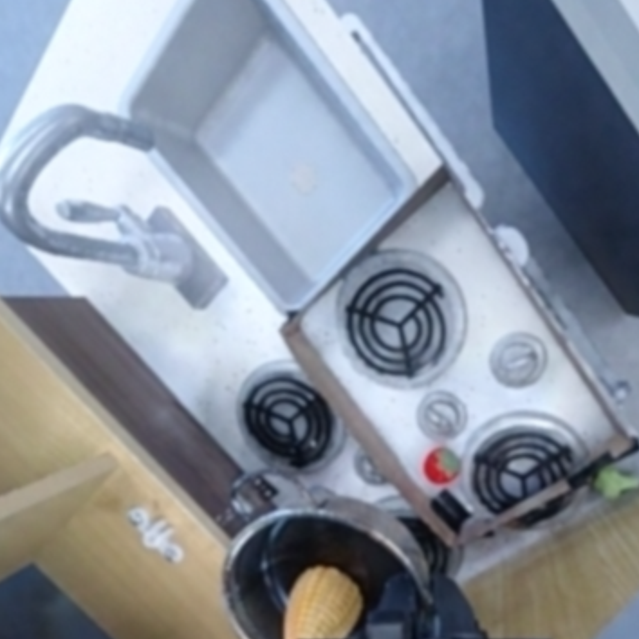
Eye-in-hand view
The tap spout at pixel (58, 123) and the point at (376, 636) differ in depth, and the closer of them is the point at (376, 636).
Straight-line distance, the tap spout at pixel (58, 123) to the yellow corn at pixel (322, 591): 323 millimetres.
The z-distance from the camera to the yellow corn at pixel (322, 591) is 169 millimetres.
